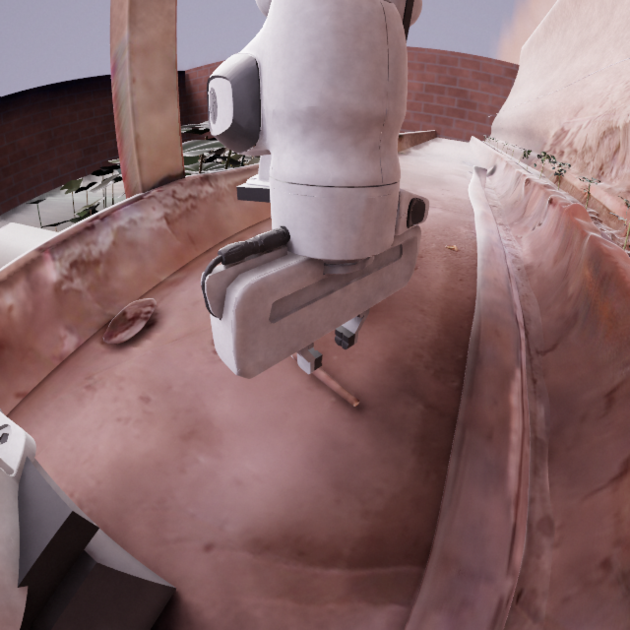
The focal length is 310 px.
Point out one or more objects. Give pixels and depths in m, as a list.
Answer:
- brown post (130,31): 0.288 m
- long flat strip (478,568): 0.145 m
- short brown wooden stick (332,382): 0.306 m

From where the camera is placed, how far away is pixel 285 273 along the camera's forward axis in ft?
0.61

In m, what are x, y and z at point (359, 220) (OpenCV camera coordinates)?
(0.026, -0.054, 0.174)

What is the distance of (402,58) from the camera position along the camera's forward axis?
0.13 metres

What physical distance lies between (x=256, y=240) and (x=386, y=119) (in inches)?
4.00

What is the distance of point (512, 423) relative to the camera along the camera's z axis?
0.808ft

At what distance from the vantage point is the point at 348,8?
0.10 meters

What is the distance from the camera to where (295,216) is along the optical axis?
0.584 ft

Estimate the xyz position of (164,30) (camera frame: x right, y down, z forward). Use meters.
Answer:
(-0.259, -0.492, 0.335)

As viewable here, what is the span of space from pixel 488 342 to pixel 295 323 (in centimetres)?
25.5

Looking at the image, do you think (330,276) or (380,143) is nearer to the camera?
(380,143)

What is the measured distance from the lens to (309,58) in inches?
4.72

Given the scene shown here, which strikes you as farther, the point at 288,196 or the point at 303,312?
the point at 303,312

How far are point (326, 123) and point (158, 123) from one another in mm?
464

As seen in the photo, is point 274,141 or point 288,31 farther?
point 274,141

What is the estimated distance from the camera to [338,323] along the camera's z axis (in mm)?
247

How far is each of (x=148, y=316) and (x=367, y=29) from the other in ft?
1.30

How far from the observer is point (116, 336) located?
1.153 feet
